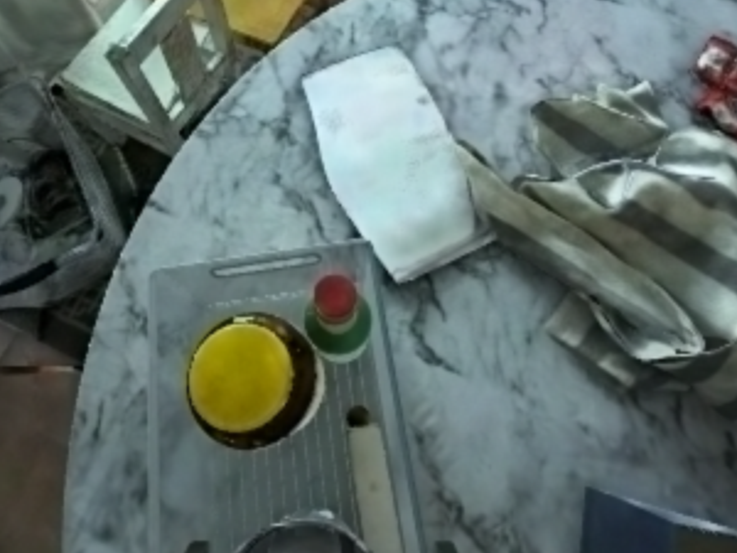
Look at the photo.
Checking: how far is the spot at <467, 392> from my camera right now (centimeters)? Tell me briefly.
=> Roughly 44.8 centimeters.
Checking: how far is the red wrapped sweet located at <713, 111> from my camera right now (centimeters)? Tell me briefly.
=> Roughly 50.1 centimeters.
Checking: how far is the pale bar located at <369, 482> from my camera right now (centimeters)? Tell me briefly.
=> Roughly 41.3 centimeters.
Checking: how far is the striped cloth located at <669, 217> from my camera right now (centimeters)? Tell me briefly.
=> Roughly 42.7 centimeters.
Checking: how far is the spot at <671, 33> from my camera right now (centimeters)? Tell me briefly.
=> Roughly 53.6 centimeters.
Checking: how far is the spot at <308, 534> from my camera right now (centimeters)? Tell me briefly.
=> Roughly 32.9 centimeters.
